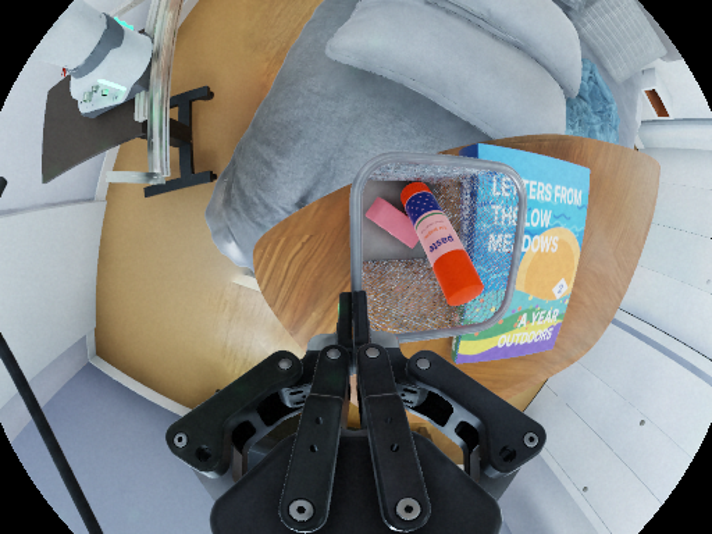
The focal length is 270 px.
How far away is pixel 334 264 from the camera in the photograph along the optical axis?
26.3cm

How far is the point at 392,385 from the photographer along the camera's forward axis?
8.3 cm

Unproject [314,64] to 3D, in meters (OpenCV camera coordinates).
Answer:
(-0.114, -0.560, 0.587)

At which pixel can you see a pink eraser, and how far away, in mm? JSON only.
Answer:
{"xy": [378, 214], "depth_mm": 226}

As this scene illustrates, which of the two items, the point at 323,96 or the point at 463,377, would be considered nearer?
the point at 463,377

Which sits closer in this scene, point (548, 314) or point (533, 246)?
point (533, 246)

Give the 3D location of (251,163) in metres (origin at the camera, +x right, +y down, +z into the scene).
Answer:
(-0.287, -0.283, 0.655)

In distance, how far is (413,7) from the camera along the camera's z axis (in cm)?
41.3

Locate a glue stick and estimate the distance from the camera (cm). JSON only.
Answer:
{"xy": [442, 251], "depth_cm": 17.3}

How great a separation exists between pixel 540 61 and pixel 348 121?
0.61m

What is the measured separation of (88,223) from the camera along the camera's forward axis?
2.873 feet

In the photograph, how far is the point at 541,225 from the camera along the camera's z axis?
224 mm

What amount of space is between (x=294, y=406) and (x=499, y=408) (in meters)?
0.08

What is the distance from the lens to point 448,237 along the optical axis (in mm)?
177

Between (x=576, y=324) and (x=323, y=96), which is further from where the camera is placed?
(x=323, y=96)

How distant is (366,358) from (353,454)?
0.04 metres

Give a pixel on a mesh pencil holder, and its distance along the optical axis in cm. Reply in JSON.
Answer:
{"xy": [381, 184], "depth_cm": 22.7}

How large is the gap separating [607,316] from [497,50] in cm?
67.1

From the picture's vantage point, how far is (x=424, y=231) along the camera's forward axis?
0.19 metres

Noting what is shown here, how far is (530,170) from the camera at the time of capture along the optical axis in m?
0.20
